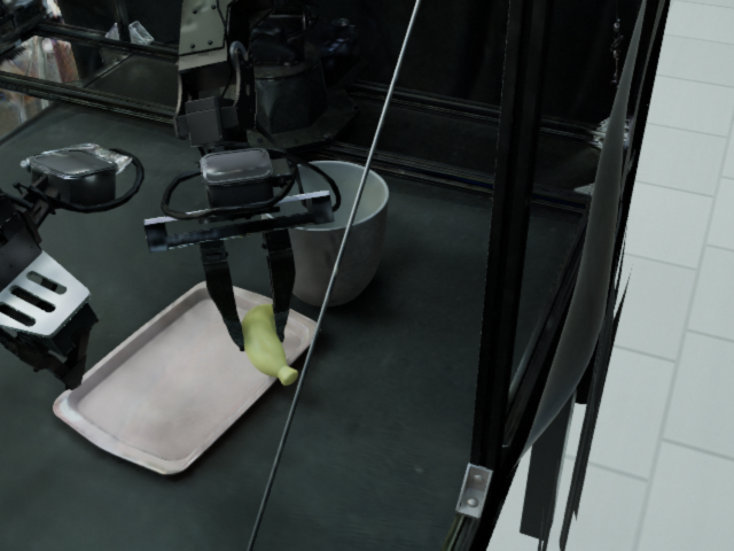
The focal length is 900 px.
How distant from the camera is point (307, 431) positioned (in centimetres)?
77.5

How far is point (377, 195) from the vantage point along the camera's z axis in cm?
89.5

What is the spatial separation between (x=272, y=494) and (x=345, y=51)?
70.2 cm

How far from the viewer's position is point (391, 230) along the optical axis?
1.007 metres

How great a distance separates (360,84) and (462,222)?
1.113ft

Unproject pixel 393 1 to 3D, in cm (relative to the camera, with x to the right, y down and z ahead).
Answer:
(3.8, -38.7, 127.8)

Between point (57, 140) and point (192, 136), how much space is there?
540 mm

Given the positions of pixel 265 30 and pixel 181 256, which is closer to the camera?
pixel 181 256

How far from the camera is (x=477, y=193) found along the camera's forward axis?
1063mm

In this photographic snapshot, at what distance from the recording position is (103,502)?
720mm

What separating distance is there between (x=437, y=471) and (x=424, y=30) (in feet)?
2.347

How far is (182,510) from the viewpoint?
2.337 ft

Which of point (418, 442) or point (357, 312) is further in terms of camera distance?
point (357, 312)

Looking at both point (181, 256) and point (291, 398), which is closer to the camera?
point (291, 398)

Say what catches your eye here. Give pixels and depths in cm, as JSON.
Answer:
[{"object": "toy banana", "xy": [259, 324], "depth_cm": 75.5}]

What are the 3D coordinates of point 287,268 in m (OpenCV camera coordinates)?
(-0.064, -0.006, 0.732)

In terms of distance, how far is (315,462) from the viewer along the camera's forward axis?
748mm

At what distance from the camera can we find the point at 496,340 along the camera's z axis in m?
0.611
